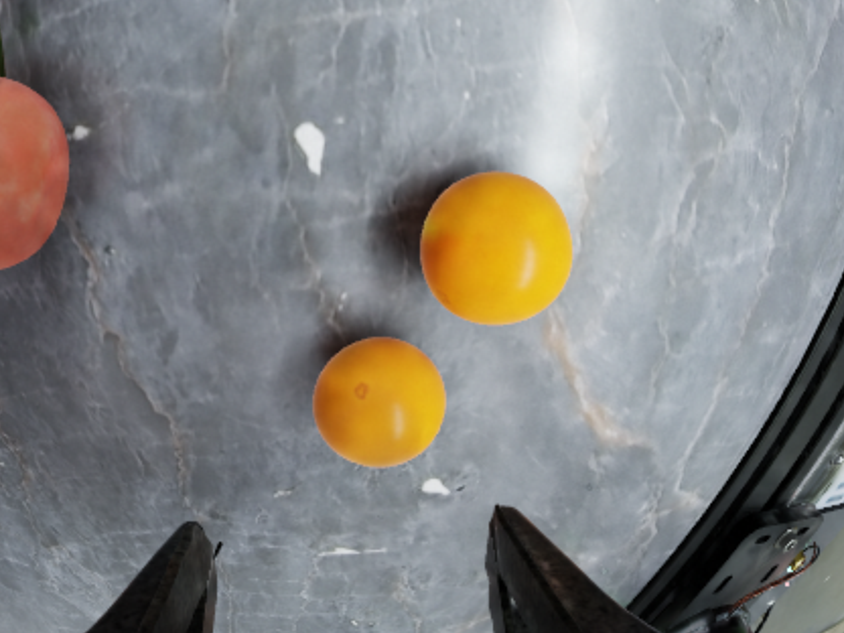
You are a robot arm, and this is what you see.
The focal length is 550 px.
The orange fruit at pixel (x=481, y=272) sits 4.0 inches from the camera.
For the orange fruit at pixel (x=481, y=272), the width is 1.2 inches.
